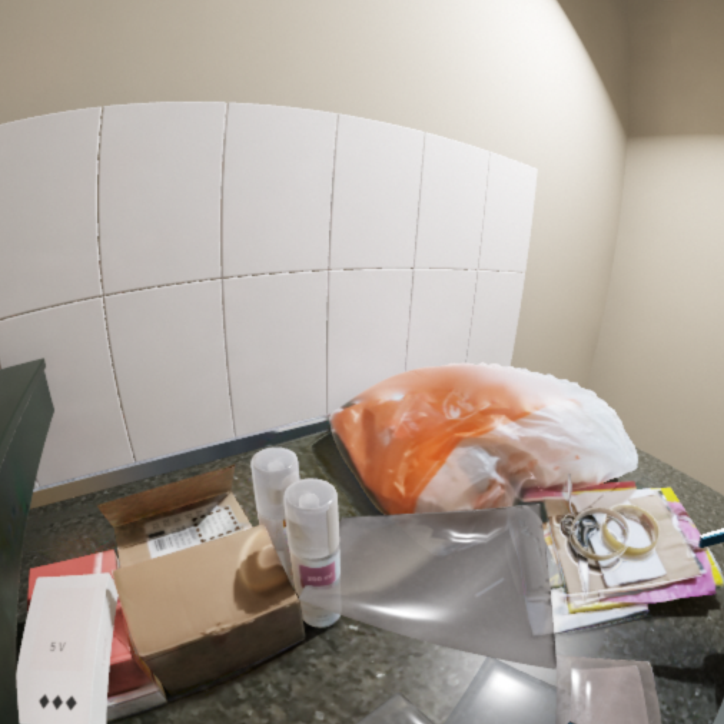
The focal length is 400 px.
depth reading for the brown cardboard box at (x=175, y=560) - 33.3 cm.
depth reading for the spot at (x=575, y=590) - 41.3 cm.
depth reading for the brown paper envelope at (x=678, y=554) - 42.0 cm.
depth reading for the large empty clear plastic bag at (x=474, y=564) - 43.0 cm.
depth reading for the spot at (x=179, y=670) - 28.4 cm.
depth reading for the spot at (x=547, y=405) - 57.6 cm.
